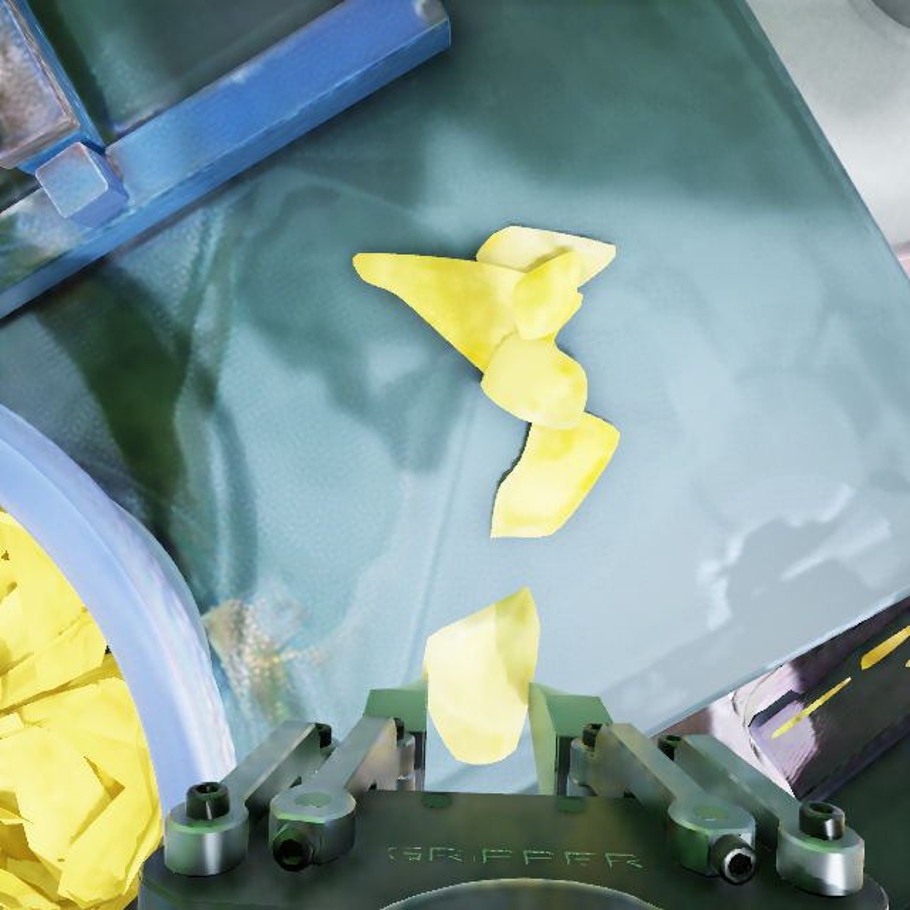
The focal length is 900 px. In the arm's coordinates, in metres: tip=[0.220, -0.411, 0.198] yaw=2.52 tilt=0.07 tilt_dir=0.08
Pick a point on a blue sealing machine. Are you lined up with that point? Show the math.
Blue sealing machine: at (91, 189)
Going straight down, the gripper lands at: (484, 578)
Error right in the picture ≈ -0.141 m
Error up in the picture ≈ 0.140 m
Picture right, in the arm's axes = (cos(yaw), sin(yaw)) = (cos(2.52), sin(2.52)) = (-0.813, 0.582)
Picture up, in the arm's axes = (-sin(yaw), cos(yaw)) = (-0.582, -0.813)
Move = error right × picture right + error up × picture up = -0.141 × (-0.813, 0.582) + 0.140 × (-0.582, -0.813) = (0.033, -0.196) m
Goal = tip + move = (0.220, -0.411) + (0.033, -0.196) = (0.253, -0.607) m
Length of the move = √(0.033² + (-0.196)²) = 0.199 m
Lined up (within 0.02 m)? 0.199 ≥ 0.02, so no
